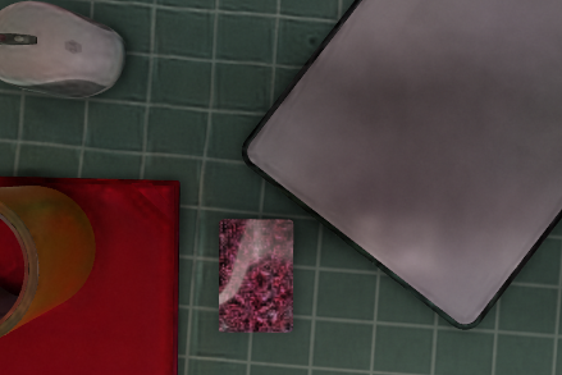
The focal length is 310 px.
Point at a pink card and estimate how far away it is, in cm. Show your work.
Location: (250, 278)
Edges: (256, 219), (256, 332)
Span in the image = 332 - 219 = 113 px
Actual span ≈ 8.7 cm
Distance from the camera = focal length × actual span / span in the image = 310 × 8.7 / 113 = 23.9 cm
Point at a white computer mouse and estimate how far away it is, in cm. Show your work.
Location: (77, 44)
Edges: (44, 94), (65, 7)
Span in the image = √((65 - 44)² + (94 - 7)²) = 89 px
Actual span ≈ 6.2 cm
Distance from the camera = focal length × actual span / span in the image = 310 × 6.2 / 89 = 21.6 cm
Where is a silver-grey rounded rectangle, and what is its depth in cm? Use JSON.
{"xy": [526, 72], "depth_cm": 23.9}
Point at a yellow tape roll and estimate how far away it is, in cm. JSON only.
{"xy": [62, 241], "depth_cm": 20.5}
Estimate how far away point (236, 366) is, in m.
0.242
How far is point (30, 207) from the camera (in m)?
0.196
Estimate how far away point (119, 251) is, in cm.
23.7
